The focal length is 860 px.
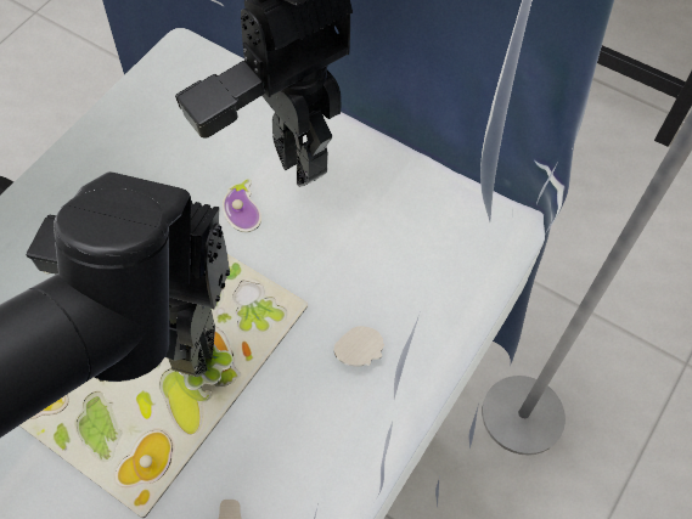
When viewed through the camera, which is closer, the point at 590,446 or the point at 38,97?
the point at 590,446

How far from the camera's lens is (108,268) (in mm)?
539

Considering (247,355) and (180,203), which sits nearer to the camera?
(180,203)

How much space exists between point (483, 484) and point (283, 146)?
934 millimetres

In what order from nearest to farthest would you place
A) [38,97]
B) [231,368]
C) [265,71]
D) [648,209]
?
[265,71] → [231,368] → [648,209] → [38,97]

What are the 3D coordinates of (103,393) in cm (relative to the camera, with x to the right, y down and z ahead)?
(-26.2, 14.5, 91.7)

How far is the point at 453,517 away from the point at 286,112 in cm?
100.5

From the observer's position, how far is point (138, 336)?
22.90 inches

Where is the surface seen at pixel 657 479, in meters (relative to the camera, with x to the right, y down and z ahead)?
(0.587, 0.416, 1.653)

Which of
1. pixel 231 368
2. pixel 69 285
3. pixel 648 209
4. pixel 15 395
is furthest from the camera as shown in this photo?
pixel 648 209

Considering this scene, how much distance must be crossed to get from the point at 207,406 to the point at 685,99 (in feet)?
4.73

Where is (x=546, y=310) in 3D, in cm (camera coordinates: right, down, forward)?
(42.1, 10.7, 182.9)

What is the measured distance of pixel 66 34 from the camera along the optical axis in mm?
2198

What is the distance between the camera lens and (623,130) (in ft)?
6.83

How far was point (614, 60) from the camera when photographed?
1.96 m

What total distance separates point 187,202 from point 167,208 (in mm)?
38

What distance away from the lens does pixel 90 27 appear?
2.21 m

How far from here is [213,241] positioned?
656 mm

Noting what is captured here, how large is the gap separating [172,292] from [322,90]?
269 millimetres

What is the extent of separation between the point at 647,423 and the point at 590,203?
0.52 metres

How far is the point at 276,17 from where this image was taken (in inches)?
29.39

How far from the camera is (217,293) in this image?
71.7 centimetres
